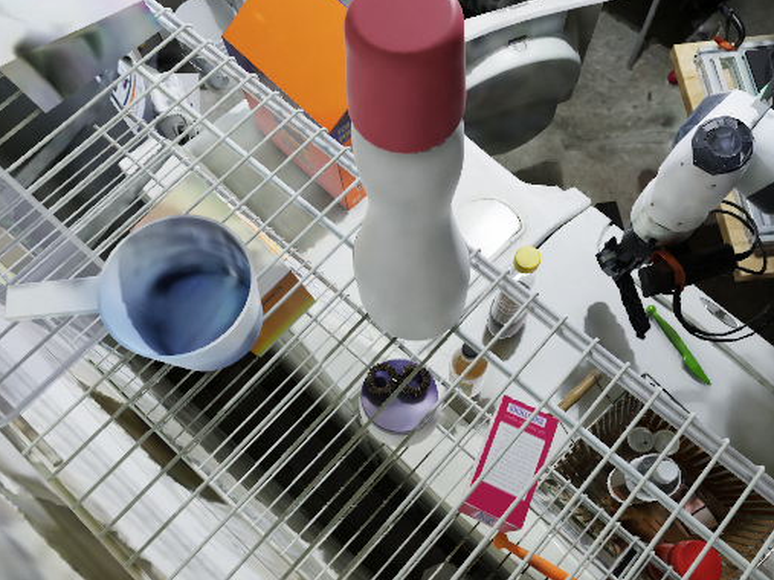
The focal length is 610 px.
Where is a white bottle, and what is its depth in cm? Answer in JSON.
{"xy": [416, 191], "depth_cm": 25.0}
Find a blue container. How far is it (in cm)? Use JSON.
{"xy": [141, 299], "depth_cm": 38.9}
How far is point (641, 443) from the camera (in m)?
0.970
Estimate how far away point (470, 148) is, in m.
1.260
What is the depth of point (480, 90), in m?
1.519
